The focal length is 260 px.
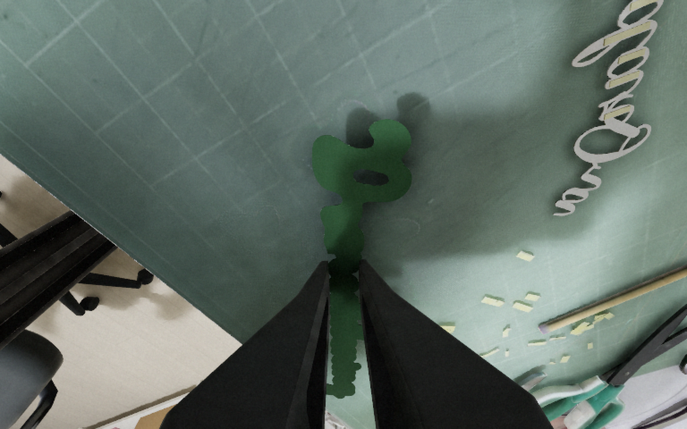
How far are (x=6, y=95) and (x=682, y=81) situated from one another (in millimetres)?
254

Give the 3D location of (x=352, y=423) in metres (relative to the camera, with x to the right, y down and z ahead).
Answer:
(0.009, 0.191, 0.234)

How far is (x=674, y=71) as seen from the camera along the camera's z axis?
0.326ft

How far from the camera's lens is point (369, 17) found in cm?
8.6

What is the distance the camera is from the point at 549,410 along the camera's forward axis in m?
0.223

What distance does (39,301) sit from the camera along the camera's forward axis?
1.223 ft

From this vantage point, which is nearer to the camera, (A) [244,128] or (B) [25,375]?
(A) [244,128]

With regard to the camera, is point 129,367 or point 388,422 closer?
point 388,422

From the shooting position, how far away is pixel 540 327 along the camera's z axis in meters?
0.172

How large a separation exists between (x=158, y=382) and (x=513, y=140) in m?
2.029

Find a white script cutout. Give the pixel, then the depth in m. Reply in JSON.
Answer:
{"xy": [624, 30], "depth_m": 0.090}

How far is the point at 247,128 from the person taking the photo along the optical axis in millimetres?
101

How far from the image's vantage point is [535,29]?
9.0 centimetres

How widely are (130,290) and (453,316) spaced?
4.600 ft

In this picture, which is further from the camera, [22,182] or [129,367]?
[129,367]

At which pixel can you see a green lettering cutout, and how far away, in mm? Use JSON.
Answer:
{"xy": [391, 141], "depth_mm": 84}

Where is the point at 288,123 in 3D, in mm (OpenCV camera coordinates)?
(-22, -36, 101)

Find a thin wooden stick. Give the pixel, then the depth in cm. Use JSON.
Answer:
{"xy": [594, 309], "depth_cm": 16.2}

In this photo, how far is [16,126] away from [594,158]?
0.234m

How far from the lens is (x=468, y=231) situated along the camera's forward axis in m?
0.133
